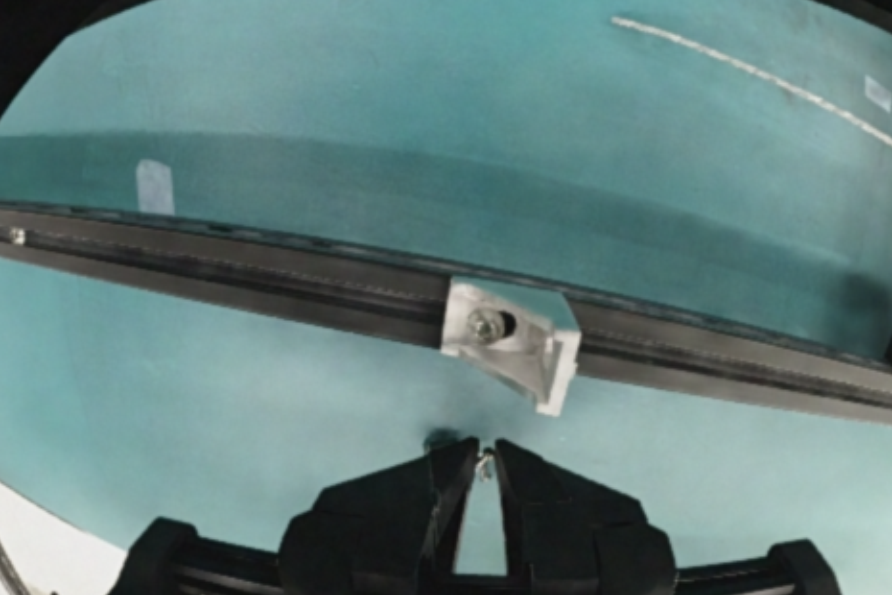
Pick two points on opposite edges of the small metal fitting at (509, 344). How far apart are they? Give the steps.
Physical span ≈ 2.3 cm
Endpoints: (503, 383), (519, 286)
Apparent span = sqrt((519 - 503)^2 + (383 - 286)^2) = 98 px
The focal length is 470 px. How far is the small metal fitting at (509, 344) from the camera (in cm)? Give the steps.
Distance from the camera = focal length * physical span / apparent span = 470 * 2.3 / 98 = 11.0 cm
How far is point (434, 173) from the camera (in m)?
0.140
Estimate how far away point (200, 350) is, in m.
0.163
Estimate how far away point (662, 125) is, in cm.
13.2
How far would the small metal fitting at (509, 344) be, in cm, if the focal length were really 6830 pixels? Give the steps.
Distance from the camera = focal length * physical span / apparent span = 6830 * 2.3 / 98 = 160.3 cm
